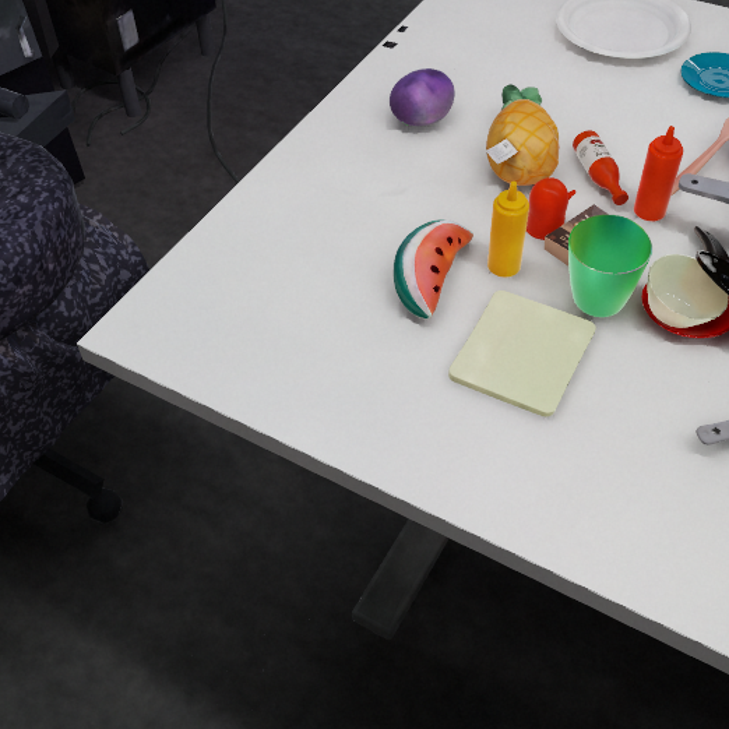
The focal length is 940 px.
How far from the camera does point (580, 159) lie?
1075mm

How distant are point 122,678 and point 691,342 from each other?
105.4 centimetres

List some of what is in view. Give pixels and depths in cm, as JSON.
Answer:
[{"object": "pale yellow-green square slab", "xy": [541, 348], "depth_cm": 90.4}, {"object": "toy watermelon slice", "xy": [416, 273], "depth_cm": 92.2}, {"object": "toy pineapple", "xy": [517, 154], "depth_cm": 101.3}, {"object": "green cup", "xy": [598, 275], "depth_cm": 87.2}]

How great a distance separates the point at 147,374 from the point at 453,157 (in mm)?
449

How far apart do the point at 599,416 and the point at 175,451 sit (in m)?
1.082

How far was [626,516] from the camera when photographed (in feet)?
2.626

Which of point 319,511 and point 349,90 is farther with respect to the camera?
point 319,511

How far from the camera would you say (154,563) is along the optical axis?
1.634 meters

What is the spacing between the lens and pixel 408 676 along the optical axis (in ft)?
4.934

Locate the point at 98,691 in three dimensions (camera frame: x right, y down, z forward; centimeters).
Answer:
(-41.6, 51.1, 150.0)

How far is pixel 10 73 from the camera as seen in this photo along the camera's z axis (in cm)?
195.0

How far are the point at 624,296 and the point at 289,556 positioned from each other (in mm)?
913

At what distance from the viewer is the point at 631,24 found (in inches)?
49.88

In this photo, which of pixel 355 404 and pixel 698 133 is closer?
pixel 355 404

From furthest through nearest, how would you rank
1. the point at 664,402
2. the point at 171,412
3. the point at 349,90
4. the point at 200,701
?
the point at 171,412
the point at 200,701
the point at 349,90
the point at 664,402

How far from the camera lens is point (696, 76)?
3.887 feet

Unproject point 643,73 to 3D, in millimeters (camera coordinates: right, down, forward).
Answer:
(360, -376, 1197)

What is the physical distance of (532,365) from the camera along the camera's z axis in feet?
2.925
